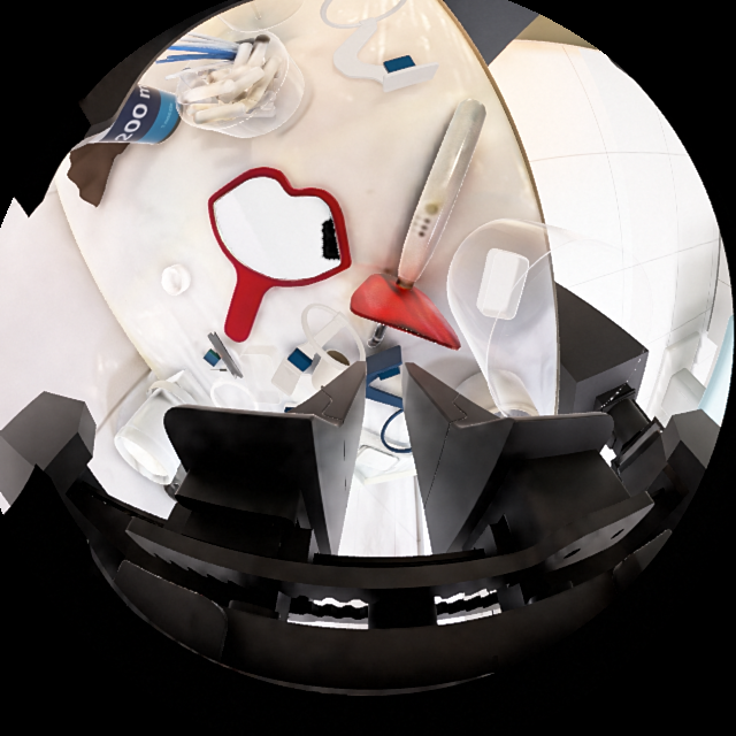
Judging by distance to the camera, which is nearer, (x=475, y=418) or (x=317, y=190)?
(x=475, y=418)

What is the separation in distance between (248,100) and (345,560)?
0.22 m

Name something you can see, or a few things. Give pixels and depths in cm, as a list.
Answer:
- red hand mirror (290,228): 18.4 cm
- curing light (450,167): 13.5 cm
- white ring holder (397,76): 9.8 cm
- white cotton rolls (238,99): 9.8 cm
- clear cup (280,93): 9.8 cm

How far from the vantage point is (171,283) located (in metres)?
0.21

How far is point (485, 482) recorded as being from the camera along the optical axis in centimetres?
4.3

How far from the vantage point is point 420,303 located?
0.580ft

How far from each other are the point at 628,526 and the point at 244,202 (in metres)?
0.26

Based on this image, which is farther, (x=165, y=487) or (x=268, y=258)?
(x=165, y=487)

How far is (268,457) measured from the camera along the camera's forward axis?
40mm

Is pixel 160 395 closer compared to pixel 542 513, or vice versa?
pixel 542 513

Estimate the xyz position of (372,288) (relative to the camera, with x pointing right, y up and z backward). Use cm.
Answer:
(0.3, 5.1, -16.8)

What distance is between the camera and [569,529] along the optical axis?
2.5cm

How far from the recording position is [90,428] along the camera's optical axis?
3.1 centimetres

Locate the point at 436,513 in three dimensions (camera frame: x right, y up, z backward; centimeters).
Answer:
(1.9, -4.1, -6.7)

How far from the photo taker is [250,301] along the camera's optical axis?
0.718ft

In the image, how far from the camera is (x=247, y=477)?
43 millimetres

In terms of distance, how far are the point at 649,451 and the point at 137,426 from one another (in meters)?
0.53

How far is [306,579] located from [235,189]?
0.780 ft
